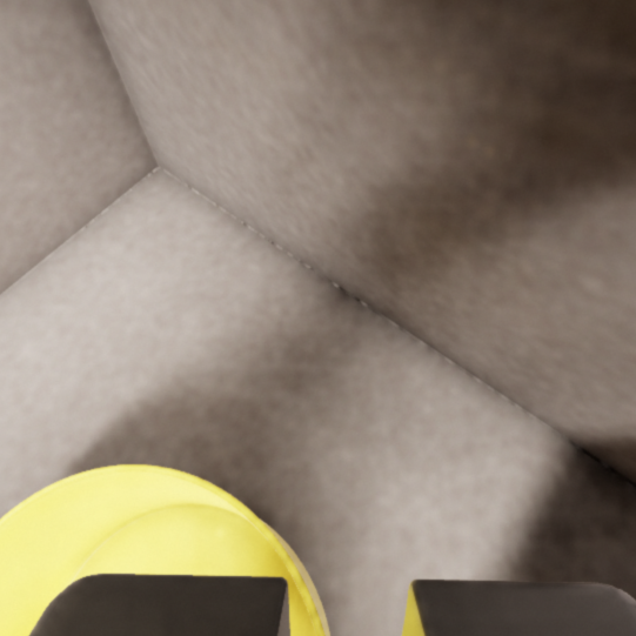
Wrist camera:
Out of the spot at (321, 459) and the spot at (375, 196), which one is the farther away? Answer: spot at (321, 459)
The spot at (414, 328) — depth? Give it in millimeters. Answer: 242
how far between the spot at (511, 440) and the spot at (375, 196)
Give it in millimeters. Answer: 122
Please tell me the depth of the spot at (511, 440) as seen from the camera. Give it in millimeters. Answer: 225
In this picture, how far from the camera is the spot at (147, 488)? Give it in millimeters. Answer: 160
